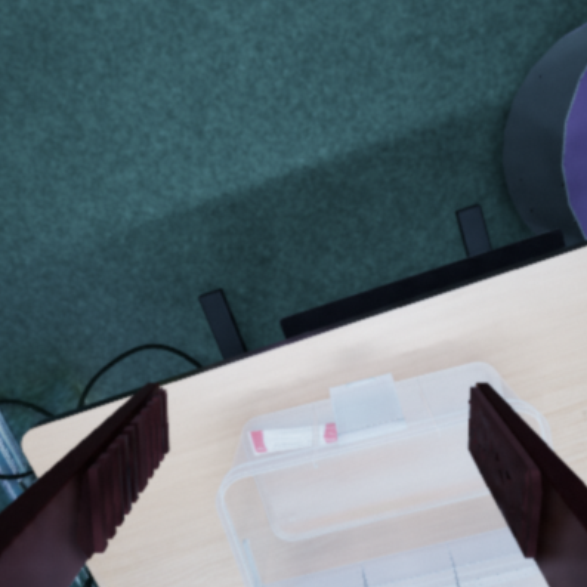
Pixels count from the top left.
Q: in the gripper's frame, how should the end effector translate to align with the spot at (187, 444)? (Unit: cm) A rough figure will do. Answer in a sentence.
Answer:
You'd go 17 cm left and 22 cm down.
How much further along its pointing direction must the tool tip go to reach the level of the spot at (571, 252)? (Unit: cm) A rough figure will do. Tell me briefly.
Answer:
35 cm.
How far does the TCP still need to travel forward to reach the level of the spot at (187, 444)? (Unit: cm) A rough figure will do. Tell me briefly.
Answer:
35 cm.
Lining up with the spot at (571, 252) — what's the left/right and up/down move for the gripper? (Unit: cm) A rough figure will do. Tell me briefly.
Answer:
About 26 cm right and 1 cm up.
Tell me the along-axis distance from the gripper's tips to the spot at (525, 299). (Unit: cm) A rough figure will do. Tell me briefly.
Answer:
Something like 35 cm.
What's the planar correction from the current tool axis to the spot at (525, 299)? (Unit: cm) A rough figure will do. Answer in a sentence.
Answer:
Move 22 cm right and 5 cm down.
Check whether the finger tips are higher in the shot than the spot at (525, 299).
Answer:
No.
